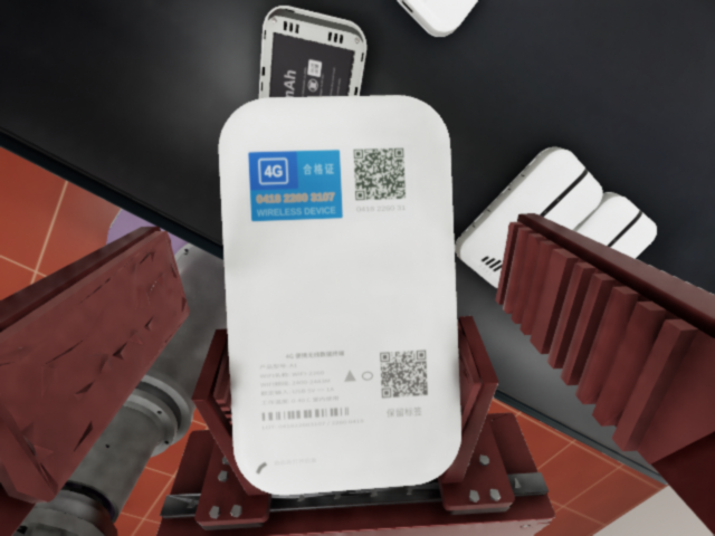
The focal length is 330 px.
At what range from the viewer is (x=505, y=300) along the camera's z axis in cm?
7.6

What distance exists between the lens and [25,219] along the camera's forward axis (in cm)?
105.7

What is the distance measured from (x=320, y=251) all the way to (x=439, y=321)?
37 millimetres

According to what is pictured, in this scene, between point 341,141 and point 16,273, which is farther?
point 16,273

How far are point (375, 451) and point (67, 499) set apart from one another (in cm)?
41.8

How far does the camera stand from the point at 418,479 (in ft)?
0.29

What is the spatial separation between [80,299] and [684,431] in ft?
0.26

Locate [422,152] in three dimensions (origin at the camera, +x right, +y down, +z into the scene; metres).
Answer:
(0.017, -0.031, 0.088)

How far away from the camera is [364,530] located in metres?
0.13

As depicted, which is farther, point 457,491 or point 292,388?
point 457,491

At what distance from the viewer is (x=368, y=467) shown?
0.09m

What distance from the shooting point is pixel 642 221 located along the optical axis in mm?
257

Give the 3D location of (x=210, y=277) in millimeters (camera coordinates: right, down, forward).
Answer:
(-315, 20, 708)

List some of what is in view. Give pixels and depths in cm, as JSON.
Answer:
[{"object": "open pocket router", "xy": [313, 26], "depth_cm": 19.3}]

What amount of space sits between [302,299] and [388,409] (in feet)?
0.12

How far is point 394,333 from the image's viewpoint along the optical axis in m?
0.09

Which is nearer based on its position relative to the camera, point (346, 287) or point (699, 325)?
point (699, 325)

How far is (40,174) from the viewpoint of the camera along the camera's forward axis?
1004mm
